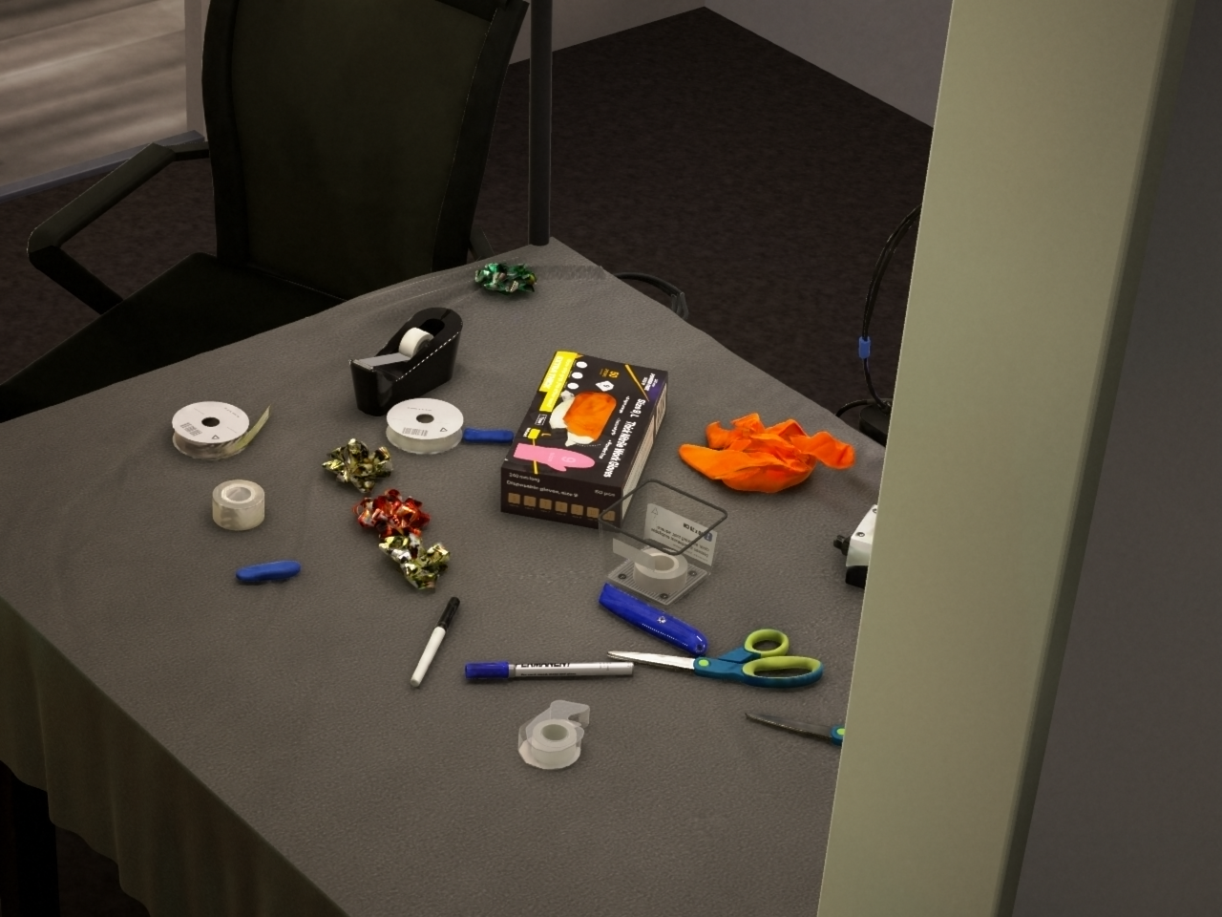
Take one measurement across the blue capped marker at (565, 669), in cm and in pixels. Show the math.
Real size ≈ 12.1 cm
Edge pixels: (508, 670), (633, 668)
Apparent size = √((633 − 508)² + (670 − 668)²) = 125 px
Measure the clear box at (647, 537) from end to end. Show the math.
Real size ≈ 13.2 cm
Edge pixels: (598, 515), (713, 566)
Apparent size = √((713 − 598)² + (566 − 515)²) = 126 px
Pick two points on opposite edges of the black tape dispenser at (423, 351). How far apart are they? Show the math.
Real size ≈ 15.0 cm
Edge pixels: (355, 398), (462, 326)
Apparent size = √((462 − 355)² + (398 − 326)²) = 129 px
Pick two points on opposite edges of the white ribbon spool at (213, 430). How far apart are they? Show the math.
Real size ≈ 9.1 cm
Edge pixels: (174, 430), (258, 430)
Apparent size = 258 − 174 = 84 px
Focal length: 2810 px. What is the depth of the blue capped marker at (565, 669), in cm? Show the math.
Distance from the camera = focal length × real size / apparent size = 2810 × 12.1 / 125 = 272.0 cm
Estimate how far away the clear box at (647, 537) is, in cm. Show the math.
Distance from the camera = focal length × real size / apparent size = 2810 × 13.2 / 126 = 294.4 cm
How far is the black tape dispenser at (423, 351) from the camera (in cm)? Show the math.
Distance from the camera = focal length × real size / apparent size = 2810 × 15.0 / 129 = 326.7 cm
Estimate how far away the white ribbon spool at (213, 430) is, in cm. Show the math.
Distance from the camera = focal length × real size / apparent size = 2810 × 9.1 / 84 = 304.4 cm
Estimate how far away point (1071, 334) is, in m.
1.26
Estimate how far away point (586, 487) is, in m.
2.90
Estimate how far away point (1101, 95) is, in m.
1.20
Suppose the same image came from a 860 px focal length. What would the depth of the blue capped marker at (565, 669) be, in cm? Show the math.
Distance from the camera = focal length × real size / apparent size = 860 × 12.1 / 125 = 83.2 cm
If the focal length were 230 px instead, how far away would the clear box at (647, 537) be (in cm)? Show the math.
Distance from the camera = focal length × real size / apparent size = 230 × 13.2 / 126 = 24.1 cm
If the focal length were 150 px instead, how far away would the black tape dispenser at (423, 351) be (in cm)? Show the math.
Distance from the camera = focal length × real size / apparent size = 150 × 15.0 / 129 = 17.4 cm
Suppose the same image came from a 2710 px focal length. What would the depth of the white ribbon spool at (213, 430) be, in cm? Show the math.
Distance from the camera = focal length × real size / apparent size = 2710 × 9.1 / 84 = 293.6 cm
